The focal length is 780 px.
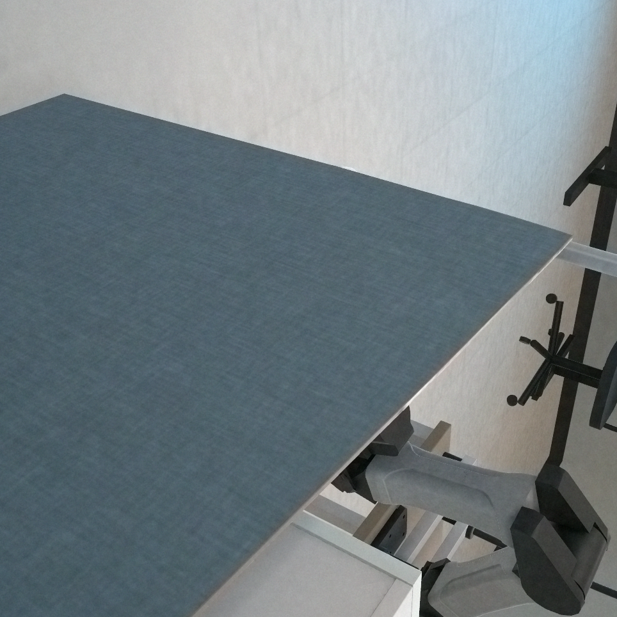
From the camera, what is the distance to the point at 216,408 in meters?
0.600

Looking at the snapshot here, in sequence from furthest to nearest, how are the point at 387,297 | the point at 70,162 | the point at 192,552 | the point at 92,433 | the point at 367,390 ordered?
the point at 70,162 > the point at 387,297 > the point at 367,390 > the point at 92,433 > the point at 192,552

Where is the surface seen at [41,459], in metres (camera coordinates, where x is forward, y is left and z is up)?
(0.556, 0.190, -0.108)

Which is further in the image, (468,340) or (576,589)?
(576,589)

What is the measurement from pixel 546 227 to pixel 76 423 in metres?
0.531

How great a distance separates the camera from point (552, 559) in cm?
74.6

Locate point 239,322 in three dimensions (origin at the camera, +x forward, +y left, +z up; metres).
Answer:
(0.696, 0.061, -0.013)

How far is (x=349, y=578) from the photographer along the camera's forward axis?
500 millimetres

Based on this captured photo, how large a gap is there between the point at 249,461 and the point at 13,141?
2.301 ft

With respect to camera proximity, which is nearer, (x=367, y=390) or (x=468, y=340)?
(x=367, y=390)

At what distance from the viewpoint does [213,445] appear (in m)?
0.566

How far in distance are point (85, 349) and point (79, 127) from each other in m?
0.536

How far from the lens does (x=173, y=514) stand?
51.3 cm

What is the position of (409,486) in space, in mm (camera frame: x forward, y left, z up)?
(846, -110, -194)

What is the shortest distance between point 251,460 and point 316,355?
13.1 centimetres

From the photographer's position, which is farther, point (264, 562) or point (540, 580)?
point (540, 580)

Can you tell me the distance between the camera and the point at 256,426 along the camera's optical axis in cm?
58.3

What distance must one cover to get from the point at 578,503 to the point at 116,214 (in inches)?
23.01

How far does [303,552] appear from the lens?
0.518 meters

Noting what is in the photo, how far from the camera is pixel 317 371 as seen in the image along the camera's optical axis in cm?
63.7

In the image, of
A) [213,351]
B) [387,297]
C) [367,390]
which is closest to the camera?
[367,390]

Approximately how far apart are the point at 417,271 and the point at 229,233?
0.209 metres

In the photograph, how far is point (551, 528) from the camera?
2.478ft
